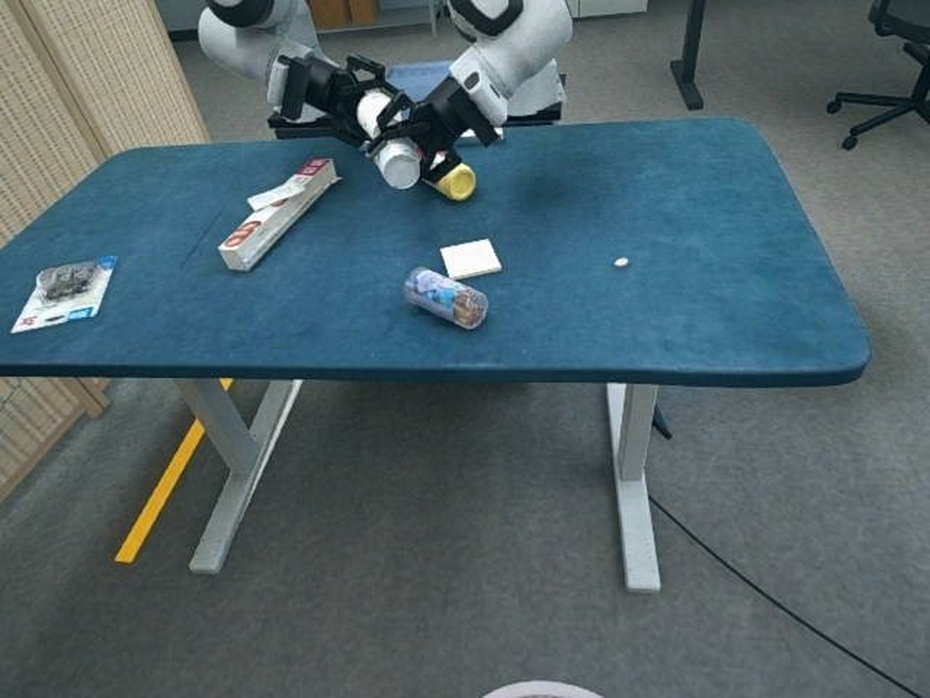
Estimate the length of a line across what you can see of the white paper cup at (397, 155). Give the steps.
Physical size ≈ 7.0 cm
Edge pixels: (388, 141), (414, 182)
Size in pixels = √((414 − 388)² + (182 − 141)²) = 49 px
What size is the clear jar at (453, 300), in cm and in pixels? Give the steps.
Physical size ≈ 11.0 cm
Edge pixels: (412, 282), (485, 315)
Size in pixels = √((485 − 412)² + (315 − 282)²) = 80 px
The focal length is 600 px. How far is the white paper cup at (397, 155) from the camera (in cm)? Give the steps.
Distance from the camera = focal length × physical size / size in pixels = 600 × 7.0 / 49 = 85.7 cm
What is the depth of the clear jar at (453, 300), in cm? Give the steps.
Distance from the camera = focal length × physical size / size in pixels = 600 × 11.0 / 80 = 82.5 cm
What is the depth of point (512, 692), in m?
0.954
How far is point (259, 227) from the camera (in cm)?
97.6
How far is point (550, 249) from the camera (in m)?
0.919
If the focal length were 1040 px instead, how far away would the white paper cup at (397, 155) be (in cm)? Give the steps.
Distance from the camera = focal length × physical size / size in pixels = 1040 × 7.0 / 49 = 148.6 cm
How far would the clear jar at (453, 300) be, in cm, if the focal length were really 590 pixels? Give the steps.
Distance from the camera = focal length × physical size / size in pixels = 590 × 11.0 / 80 = 81.1 cm
